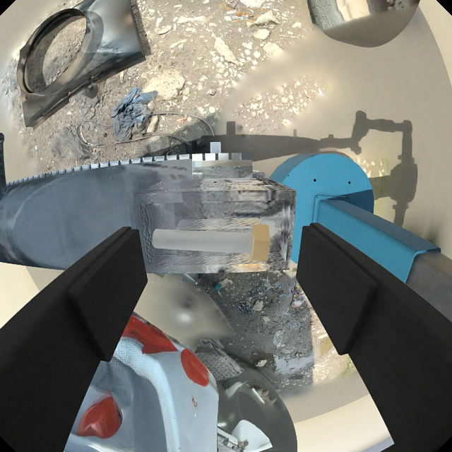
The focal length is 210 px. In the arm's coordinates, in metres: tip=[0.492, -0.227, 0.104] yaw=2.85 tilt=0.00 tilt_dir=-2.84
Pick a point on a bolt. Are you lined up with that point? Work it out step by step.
Bolt: at (227, 244)
Where the gripper would land: (221, 249)
Gap right in the image ≈ 0.003 m
Gap up in the image ≈ 0.002 m
Image right, in the arm's axes = (cos(yaw), sin(yaw)) = (cos(2.85), sin(2.85)) = (-0.958, 0.287)
Image up, in the arm's axes = (-sin(yaw), cos(yaw)) = (-0.287, -0.958)
Move = gap right × image right + gap up × image up = 0.003 × (-0.958, 0.287) + 0.002 × (-0.287, -0.958) = (-0.003, -0.001) m
Target = tip + move = (0.492, -0.227) + (-0.003, -0.001) = (0.489, -0.228) m
Distance to move = √((-0.003)² + (-0.001)²) = 0.003 m
Lined up (within 0.02 m)? 0.003 < 0.02, so yes
